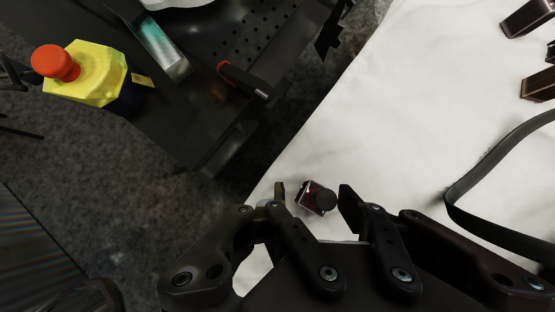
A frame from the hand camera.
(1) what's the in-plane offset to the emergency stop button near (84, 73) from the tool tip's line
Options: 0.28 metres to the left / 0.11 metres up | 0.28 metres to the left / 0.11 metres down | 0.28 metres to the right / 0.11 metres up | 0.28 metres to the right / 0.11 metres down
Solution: 0.28 metres to the left / 0.11 metres up
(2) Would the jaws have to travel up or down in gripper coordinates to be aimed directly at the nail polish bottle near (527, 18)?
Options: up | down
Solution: up
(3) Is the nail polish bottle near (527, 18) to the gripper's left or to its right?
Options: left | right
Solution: right
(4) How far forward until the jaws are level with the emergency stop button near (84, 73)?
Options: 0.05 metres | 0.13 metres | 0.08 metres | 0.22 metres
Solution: 0.13 metres
